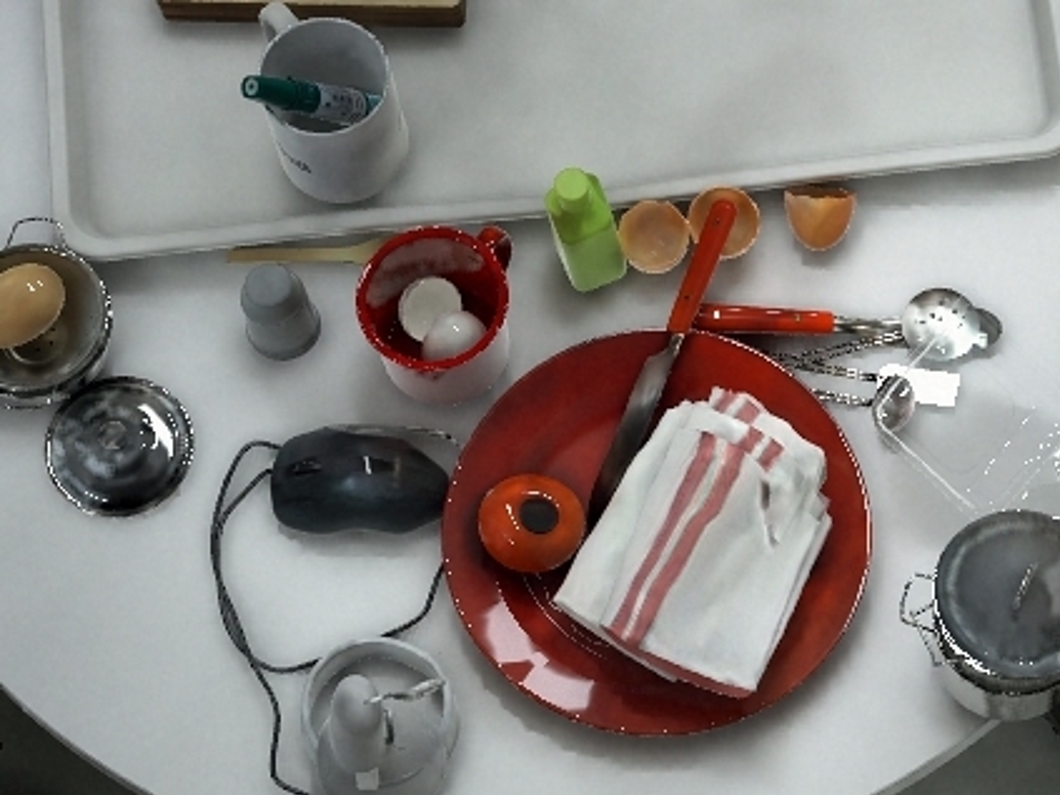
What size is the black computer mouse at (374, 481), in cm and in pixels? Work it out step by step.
Physical span: about 11.0 cm
Edge pixels: (270, 481), (450, 481)
Span in pixels = 450 - 270 = 180 px
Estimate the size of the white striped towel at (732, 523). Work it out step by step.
Physical span: about 16.5 cm
Edge pixels: (666, 671), (780, 419)
Span in pixels = sqrt((780 - 666)^2 + (671 - 419)^2) = 277 px
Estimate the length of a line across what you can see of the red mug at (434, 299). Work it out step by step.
Physical span: about 11.2 cm
Edge pixels: (434, 225), (434, 403)
Span in pixels = 403 - 225 = 178 px
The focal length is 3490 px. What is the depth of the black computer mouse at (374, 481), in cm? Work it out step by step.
Distance from the camera = focal length * physical span / span in pixels = 3490 * 11.0 / 180 = 213.3 cm
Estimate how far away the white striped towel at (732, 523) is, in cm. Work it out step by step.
Distance from the camera = focal length * physical span / span in pixels = 3490 * 16.5 / 277 = 207.9 cm
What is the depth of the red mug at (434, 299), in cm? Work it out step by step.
Distance from the camera = focal length * physical span / span in pixels = 3490 * 11.2 / 178 = 219.6 cm
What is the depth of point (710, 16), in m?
2.230
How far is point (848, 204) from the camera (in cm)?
215.2
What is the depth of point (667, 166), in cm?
219.6
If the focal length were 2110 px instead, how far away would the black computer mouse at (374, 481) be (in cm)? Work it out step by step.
Distance from the camera = focal length * physical span / span in pixels = 2110 * 11.0 / 180 = 128.9 cm
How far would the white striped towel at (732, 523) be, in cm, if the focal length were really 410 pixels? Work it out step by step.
Distance from the camera = focal length * physical span / span in pixels = 410 * 16.5 / 277 = 24.4 cm
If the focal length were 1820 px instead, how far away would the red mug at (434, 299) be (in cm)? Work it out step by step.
Distance from the camera = focal length * physical span / span in pixels = 1820 * 11.2 / 178 = 114.5 cm
